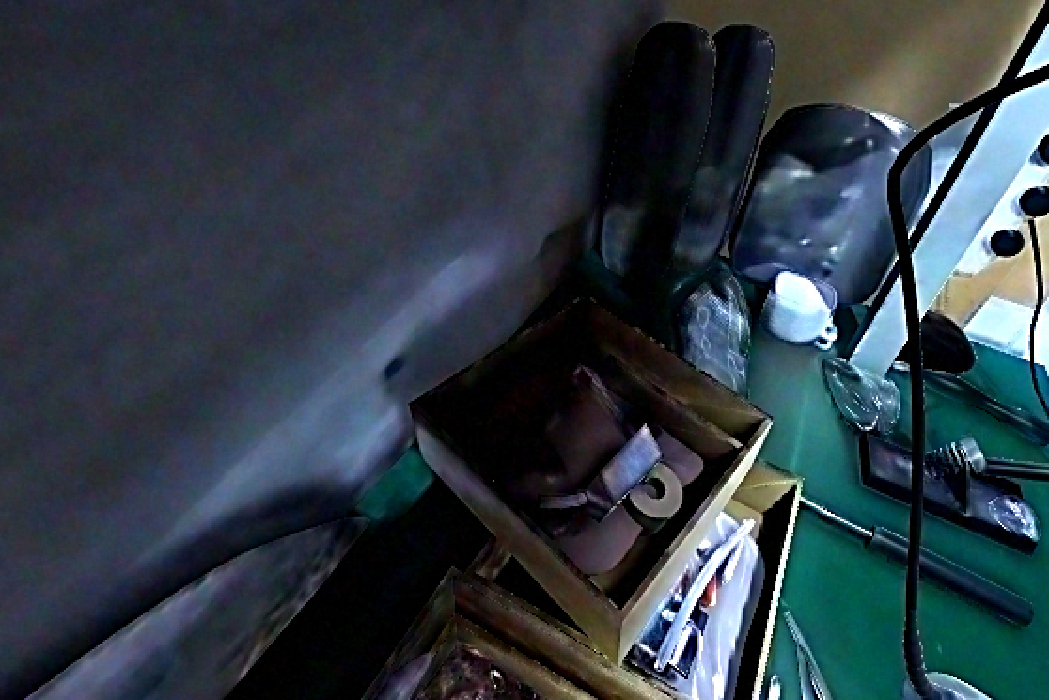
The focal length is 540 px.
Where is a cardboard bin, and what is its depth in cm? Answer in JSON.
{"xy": [593, 606], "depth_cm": 33.3}
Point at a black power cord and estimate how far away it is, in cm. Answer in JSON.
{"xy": [918, 684], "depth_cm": 28.7}
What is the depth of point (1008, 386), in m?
0.710
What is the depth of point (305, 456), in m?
0.394
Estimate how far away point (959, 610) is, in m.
0.475
